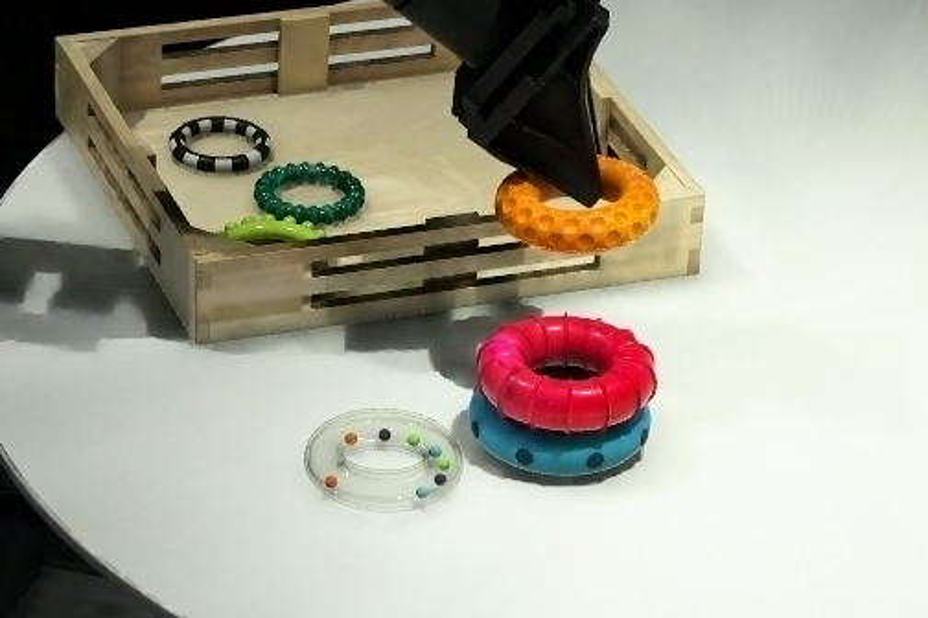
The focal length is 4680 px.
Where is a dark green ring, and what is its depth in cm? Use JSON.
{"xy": [264, 188], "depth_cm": 271.2}
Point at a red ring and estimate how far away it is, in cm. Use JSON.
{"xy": [569, 341], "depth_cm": 251.2}
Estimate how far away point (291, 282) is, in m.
2.580
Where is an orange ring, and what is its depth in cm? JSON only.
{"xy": [523, 212], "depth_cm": 250.5}
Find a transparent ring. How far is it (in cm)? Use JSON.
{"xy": [417, 442], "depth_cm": 247.3}
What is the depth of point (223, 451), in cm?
248.4
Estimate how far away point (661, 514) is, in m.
2.455
